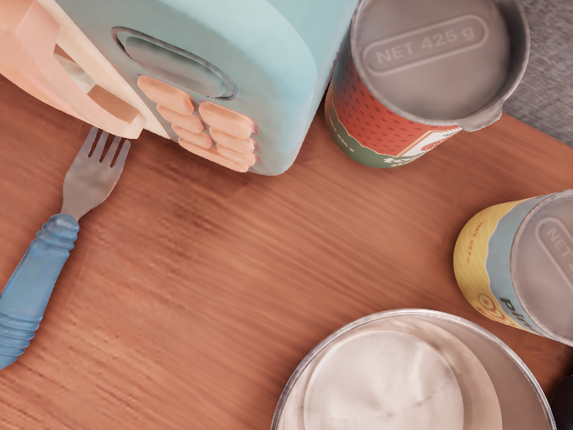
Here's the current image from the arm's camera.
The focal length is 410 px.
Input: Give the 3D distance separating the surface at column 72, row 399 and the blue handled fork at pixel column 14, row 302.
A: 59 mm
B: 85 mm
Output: A
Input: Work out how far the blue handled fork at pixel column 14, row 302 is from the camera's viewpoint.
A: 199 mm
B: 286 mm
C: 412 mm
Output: A
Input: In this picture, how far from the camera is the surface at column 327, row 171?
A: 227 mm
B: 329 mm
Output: A
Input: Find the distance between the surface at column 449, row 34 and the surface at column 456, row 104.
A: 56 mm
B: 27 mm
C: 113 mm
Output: B
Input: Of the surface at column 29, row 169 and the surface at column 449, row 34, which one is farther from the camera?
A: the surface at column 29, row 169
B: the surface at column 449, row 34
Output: A
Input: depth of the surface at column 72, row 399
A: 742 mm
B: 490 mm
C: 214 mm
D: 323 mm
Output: C
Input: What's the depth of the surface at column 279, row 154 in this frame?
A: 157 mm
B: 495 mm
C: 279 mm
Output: A
